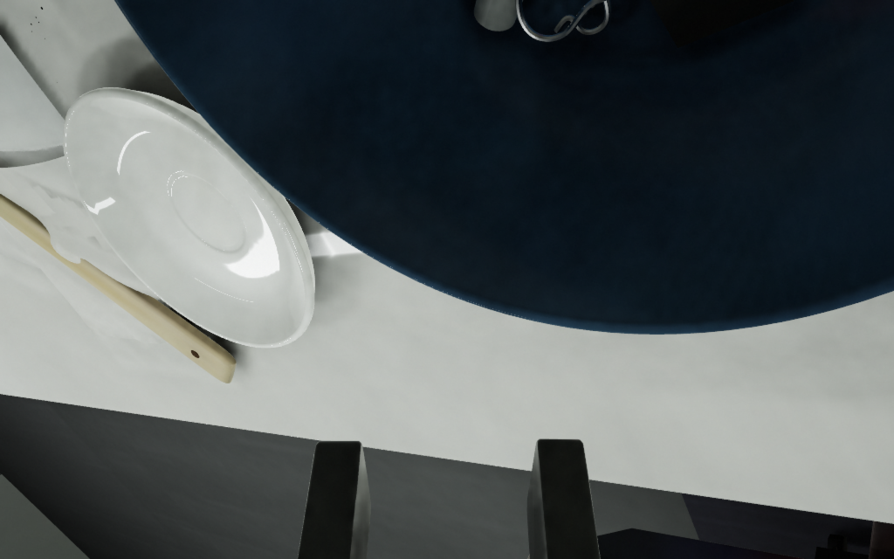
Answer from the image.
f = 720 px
Query: Distance from the jaw tips to the wooden spoon at (177, 339) along the approach axis? (in centimeters)
Result: 18
Query: teleop check: sideways distance from claw to the spot at (887, 68)? (in centimeters) Positive means right.
Result: 7
Query: how far forward along the gripper's pointing direction is the small white dish at (167, 192) relative to the finger tips
(in centimeters)
Result: 17
Query: If the end effector travels 20 centimetres straight along where it's pointed, does it stop short of the spot at (255, 227)?
Result: nope
